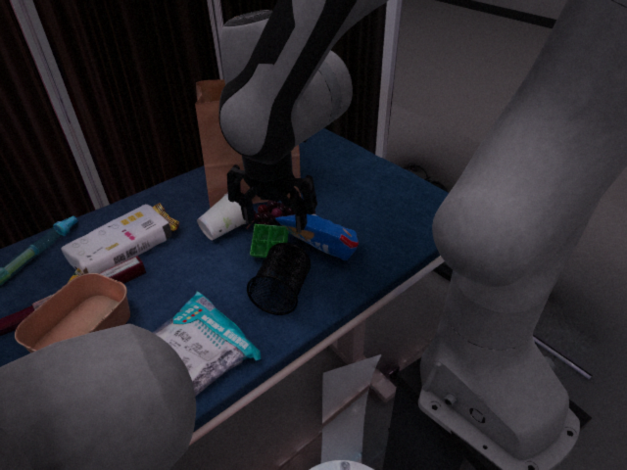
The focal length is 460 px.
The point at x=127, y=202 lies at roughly 107.8 cm from the camera.
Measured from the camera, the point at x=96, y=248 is 88.4 cm away.
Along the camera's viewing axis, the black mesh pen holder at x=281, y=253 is 80.7 cm out.
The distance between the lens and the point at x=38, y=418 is 24.3 cm.
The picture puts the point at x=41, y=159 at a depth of 105.7 cm.
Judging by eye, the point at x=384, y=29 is 133.2 cm from the camera.
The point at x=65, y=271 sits 90.4 cm from the camera.
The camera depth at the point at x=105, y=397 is 25.7 cm.
